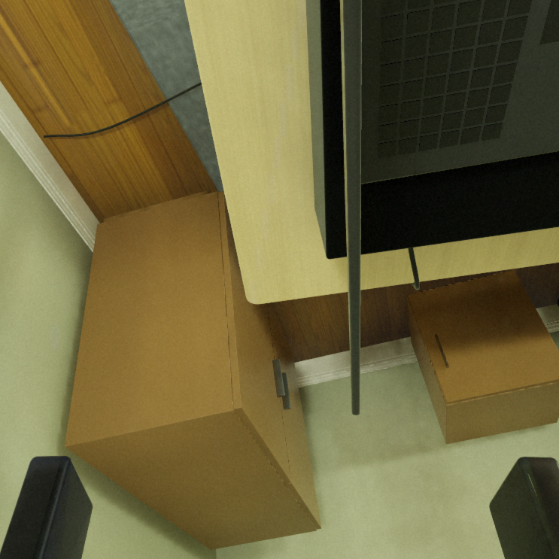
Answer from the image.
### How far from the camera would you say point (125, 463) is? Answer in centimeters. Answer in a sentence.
The z-distance from the camera to point (125, 463) is 140.8 centimeters.

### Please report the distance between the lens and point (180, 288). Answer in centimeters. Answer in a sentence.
From where the picture was taken, point (180, 288) is about 151.7 centimeters away.

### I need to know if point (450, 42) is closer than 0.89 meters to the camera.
Yes.

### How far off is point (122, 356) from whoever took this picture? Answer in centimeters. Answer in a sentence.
Seen from the camera, point (122, 356) lies at a depth of 141.7 centimeters.

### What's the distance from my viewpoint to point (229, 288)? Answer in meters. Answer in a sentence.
From the lens, point (229, 288) is about 1.479 meters away.

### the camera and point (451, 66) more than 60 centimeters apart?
No.

